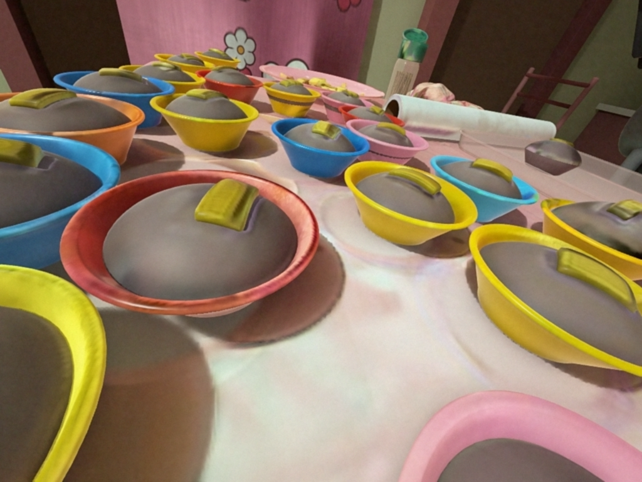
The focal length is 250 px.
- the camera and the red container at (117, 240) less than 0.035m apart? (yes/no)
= No.
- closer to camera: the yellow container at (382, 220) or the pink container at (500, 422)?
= pink container
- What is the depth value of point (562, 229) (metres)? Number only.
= 0.149
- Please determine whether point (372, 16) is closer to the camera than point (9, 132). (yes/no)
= No.
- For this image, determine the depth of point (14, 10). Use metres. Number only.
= 0.785
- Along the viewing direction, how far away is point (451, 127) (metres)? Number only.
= 0.354
